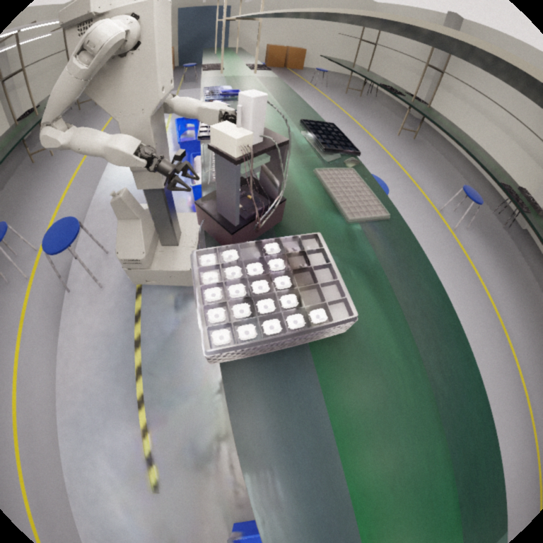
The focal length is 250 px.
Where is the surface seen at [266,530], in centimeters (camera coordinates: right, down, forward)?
(-1.4, 70.6, 41.2)

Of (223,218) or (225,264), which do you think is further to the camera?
(223,218)

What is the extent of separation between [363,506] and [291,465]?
0.281m

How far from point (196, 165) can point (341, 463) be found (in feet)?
7.210

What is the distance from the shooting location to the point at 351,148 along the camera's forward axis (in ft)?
4.798

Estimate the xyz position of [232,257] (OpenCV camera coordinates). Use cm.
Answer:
(-12.0, -4.5, 76.7)

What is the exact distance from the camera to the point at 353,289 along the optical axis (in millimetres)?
875

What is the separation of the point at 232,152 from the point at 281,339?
51.2cm

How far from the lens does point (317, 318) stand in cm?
68.6

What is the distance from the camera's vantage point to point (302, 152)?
1.369 metres

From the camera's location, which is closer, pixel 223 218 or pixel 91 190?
pixel 223 218

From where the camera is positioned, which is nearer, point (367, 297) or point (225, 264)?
point (225, 264)

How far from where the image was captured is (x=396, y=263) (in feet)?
3.175

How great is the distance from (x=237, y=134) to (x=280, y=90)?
2200 mm

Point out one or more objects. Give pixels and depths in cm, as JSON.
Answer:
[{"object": "stool", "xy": [65, 227], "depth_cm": 122.5}, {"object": "black tray", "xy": [334, 140], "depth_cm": 147.9}, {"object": "light grey tray", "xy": [348, 194], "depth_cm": 116.1}]

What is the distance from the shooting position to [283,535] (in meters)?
0.405

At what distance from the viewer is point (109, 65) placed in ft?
1.791

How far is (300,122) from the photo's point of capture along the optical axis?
160.0 cm
